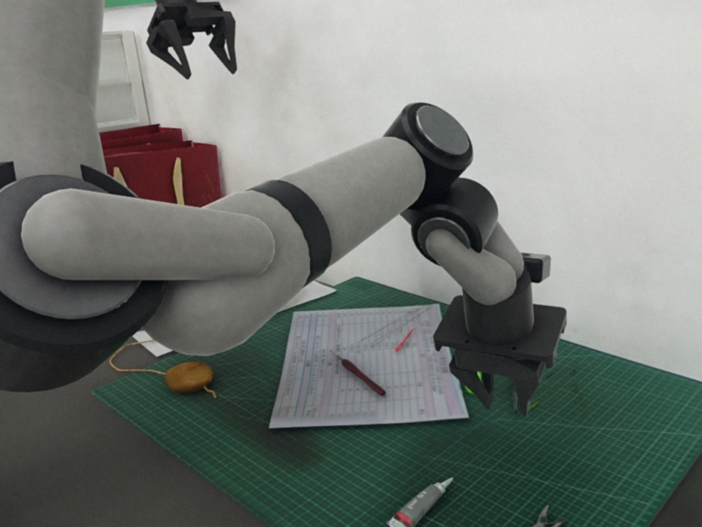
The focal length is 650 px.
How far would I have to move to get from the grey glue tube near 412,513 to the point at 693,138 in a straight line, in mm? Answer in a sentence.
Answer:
The 3D distance between the grey glue tube near 412,513 and the point at 693,138 comes to 462 mm.
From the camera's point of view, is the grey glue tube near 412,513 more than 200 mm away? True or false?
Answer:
true
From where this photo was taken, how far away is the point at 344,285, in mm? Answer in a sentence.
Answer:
The z-distance from the camera to the point at 344,285 is 1052 mm.
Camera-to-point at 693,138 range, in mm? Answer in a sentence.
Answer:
Measured from the camera, the point at 693,138 is 642 mm away.
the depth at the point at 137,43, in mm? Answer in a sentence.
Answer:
The range from the camera to the point at 137,43 is 1422 mm.
